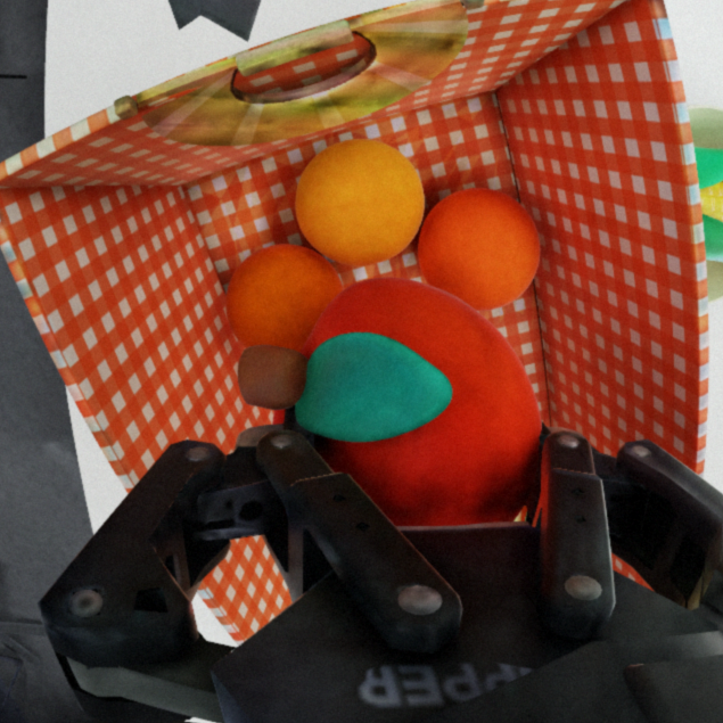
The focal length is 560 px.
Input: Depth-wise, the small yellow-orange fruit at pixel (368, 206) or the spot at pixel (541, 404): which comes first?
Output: small yellow-orange fruit at pixel (368, 206)
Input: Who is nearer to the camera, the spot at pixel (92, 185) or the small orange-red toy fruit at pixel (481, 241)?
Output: spot at pixel (92, 185)
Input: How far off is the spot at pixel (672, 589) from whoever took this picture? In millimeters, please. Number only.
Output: 108
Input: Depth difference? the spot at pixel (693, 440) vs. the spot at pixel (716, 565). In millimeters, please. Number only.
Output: 72
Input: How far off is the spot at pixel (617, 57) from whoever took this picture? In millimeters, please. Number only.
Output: 125
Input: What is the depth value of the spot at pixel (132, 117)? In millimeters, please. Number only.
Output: 114
